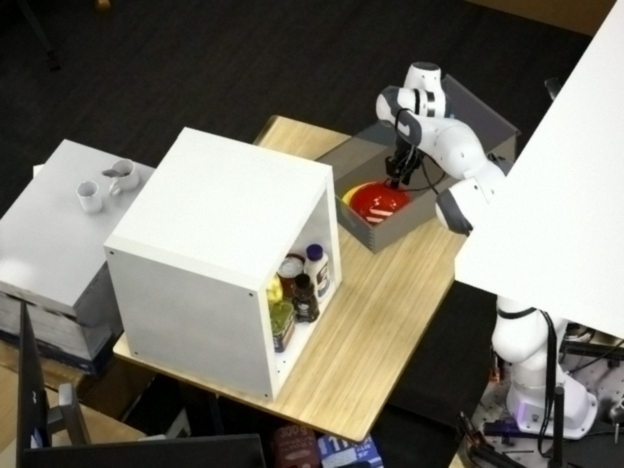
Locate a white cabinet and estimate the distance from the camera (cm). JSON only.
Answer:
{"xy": [222, 199], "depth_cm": 373.3}

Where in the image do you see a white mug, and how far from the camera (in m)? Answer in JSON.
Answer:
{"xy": [128, 184], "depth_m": 4.379}

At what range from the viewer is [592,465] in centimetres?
390.1

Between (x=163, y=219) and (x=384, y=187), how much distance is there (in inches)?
29.50

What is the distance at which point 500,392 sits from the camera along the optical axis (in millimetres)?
4091

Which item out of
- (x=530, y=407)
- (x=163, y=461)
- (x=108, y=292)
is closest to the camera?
(x=163, y=461)

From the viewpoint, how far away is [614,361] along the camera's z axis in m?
4.111

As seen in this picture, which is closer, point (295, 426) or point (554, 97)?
point (554, 97)

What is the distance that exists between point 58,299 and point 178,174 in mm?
606

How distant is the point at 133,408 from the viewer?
4564 millimetres

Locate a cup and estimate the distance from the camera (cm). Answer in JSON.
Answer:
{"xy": [91, 197], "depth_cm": 430.0}

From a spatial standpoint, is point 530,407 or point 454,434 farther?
point 454,434

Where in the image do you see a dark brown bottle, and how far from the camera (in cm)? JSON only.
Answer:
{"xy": [309, 311], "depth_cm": 391.9}

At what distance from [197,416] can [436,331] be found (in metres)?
1.321

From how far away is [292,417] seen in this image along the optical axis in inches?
150.07

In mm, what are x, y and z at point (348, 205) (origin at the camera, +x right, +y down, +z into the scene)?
(92, -71, 4095)

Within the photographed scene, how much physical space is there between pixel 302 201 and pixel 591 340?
954 millimetres

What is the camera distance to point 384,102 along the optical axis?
12.906 ft

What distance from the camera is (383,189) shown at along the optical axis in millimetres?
4229

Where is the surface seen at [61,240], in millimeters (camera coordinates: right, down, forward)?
(-672, 16, 4312)

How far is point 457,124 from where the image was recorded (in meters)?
3.744
